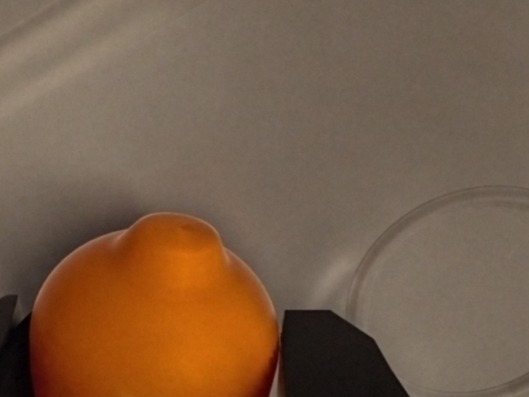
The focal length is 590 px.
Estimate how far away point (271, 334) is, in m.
0.071
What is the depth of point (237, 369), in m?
0.065
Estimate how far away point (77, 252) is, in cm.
7.4
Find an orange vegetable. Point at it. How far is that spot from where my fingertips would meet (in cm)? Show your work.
Where the fingertips would meet: pixel (159, 350), depth: about 8.6 cm
Orange vegetable: pixel (203, 370), depth: about 6.3 cm
Ahead = object depth - fingertip depth = 6.3 - 8.6 = -2.3 cm
Right of the fingertips: about 0.7 cm
Down from the fingertips: about -0.3 cm
Distance = sqrt(ahead^2 + right^2 + down^2) = sqrt((-2.3)^2 + 0.7^2 + (-0.3)^2) = 2.4 cm
